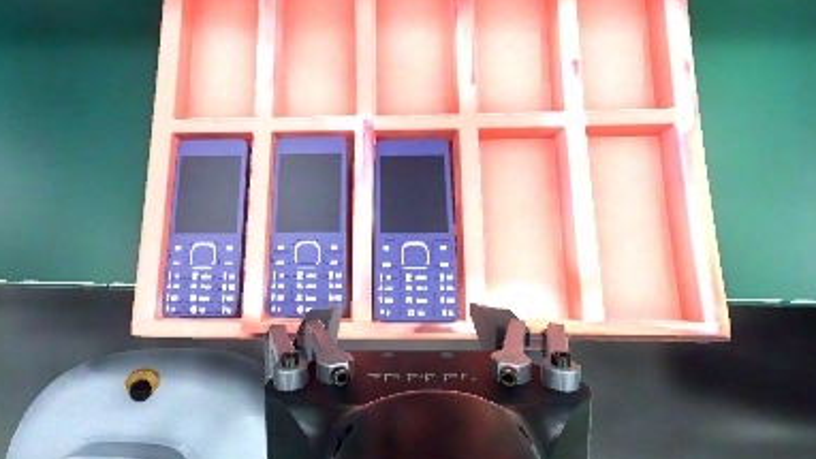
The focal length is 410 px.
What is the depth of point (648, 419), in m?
0.949
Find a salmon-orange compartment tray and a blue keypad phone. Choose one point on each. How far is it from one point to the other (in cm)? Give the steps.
Salmon-orange compartment tray: at (577, 235), depth: about 27.4 cm
Blue keypad phone: at (404, 186), depth: about 28.8 cm
Gap in the image plane: about 12.0 cm
Depth gap = 28.8 - 27.4 = 1.4 cm
Total distance = sqrt(gap in the image plane^2 + depth gap^2) = sqrt(12.0^2 + 1.4^2) = 12.1 cm
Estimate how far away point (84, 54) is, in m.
0.360
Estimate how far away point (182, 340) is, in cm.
104.3
